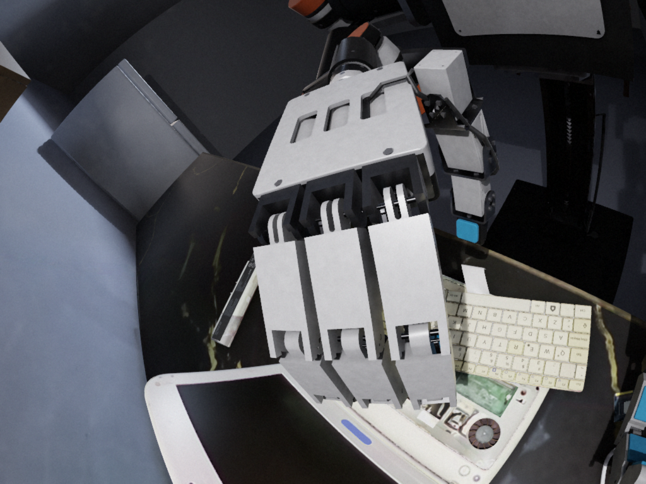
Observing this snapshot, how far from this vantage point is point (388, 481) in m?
0.186

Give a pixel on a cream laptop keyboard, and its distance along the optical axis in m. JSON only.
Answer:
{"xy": [549, 362], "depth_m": 0.204}

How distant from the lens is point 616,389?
157 mm

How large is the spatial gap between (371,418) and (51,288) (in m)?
0.723

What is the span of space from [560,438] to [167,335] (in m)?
0.751

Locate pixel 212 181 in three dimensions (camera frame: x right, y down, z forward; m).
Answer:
(-0.444, -0.246, 1.105)

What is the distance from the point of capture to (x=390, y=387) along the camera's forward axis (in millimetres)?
140

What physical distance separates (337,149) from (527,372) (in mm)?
265

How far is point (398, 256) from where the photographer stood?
11.8 cm

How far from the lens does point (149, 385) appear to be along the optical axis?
0.723 ft

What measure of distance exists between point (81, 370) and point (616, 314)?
82.8 cm

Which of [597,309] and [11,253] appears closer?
[597,309]

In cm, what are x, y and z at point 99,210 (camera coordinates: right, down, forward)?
(-108.1, -15.1, 111.8)

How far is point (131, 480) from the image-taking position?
0.277m

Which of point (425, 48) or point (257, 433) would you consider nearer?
point (425, 48)

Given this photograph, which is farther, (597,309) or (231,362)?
(231,362)

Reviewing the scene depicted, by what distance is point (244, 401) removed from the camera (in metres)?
0.252

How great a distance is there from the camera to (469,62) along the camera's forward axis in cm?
36.4
